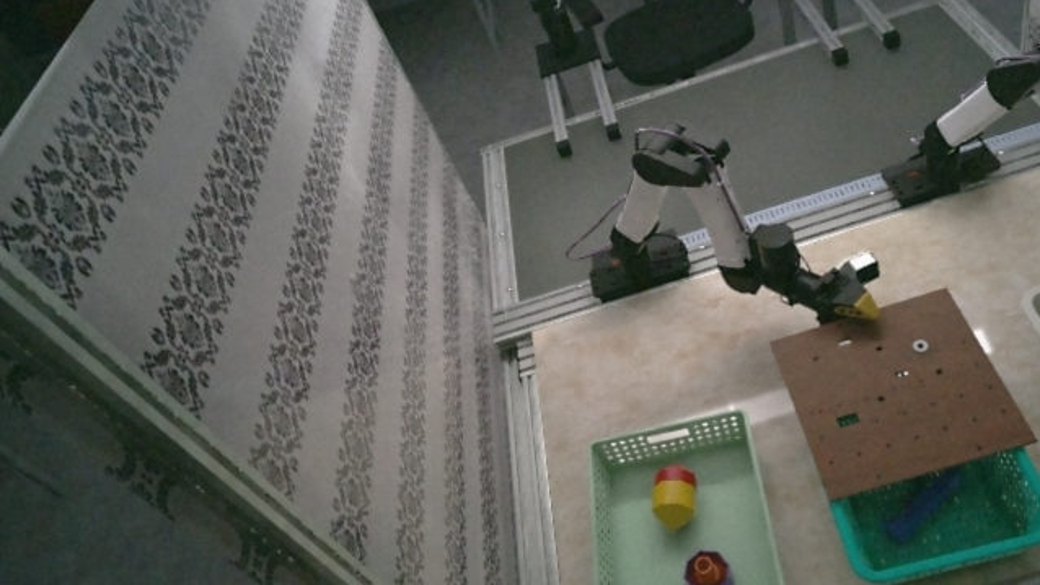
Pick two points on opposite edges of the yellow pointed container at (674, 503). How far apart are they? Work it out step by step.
Actual span ~ 7.2 cm
Edges: (674, 480), (674, 531)
Apparent span = 531 - 480 = 51 px
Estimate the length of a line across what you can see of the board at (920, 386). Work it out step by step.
Actual span ~ 28.0 cm
Edges: (800, 423), (992, 364)
Apparent span = sqrt((992 - 800)**2 + (423 - 364)**2) = 201 px
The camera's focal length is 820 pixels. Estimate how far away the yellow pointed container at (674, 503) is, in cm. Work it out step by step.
Depth = focal length * actual span / apparent span = 820 * 7.2 / 51 = 115.8 cm
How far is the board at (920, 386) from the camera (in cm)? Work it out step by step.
Depth = focal length * actual span / apparent span = 820 * 28.0 / 201 = 114.2 cm
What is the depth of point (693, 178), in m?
1.23
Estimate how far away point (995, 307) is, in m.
1.37
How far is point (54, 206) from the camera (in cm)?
56.5
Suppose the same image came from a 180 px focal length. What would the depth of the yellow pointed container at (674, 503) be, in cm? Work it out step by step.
Depth = focal length * actual span / apparent span = 180 * 7.2 / 51 = 25.4 cm
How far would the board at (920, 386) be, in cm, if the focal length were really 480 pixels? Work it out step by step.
Depth = focal length * actual span / apparent span = 480 * 28.0 / 201 = 66.9 cm
